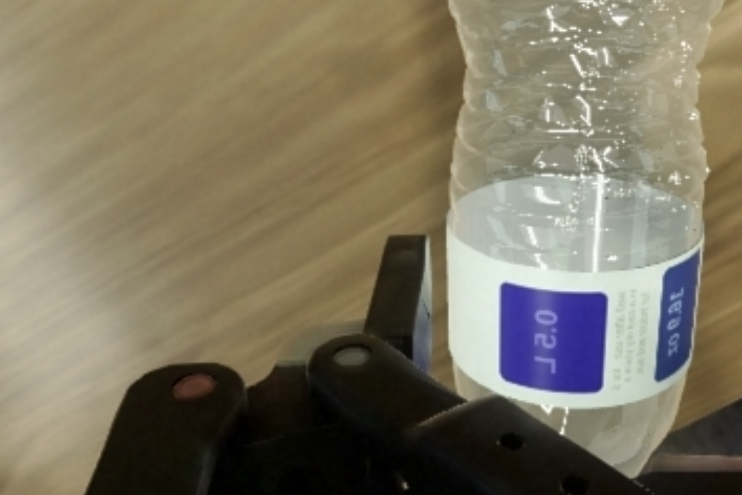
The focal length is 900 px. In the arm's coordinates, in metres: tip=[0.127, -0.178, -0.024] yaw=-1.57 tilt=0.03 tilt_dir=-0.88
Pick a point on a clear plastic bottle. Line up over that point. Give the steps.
Clear plastic bottle: pixel (560, 191)
Going straight down, the gripper lands at: (636, 206)
Error right in the image ≈ -0.016 m
Error up in the image ≈ 0.003 m
Image right, in the arm's axes = (cos(yaw), sin(yaw)) = (cos(-1.57), sin(-1.57)) = (0.001, -1.000)
Image up, in the arm's axes = (-sin(yaw), cos(yaw)) = (1.000, 0.001)
Move = error right * image right + error up * image up = -0.016 * (0.001, -1.000) + 0.003 * (1.000, 0.001) = (0.003, 0.016) m
New position = tip + move = (0.127, -0.178) + (0.003, 0.016) = (0.130, -0.162) m
Length of the move = sqrt(0.003^2 + 0.016^2) = 0.016 m
Lined up already (within 0.02 m)? 0.016 < 0.02, so yes
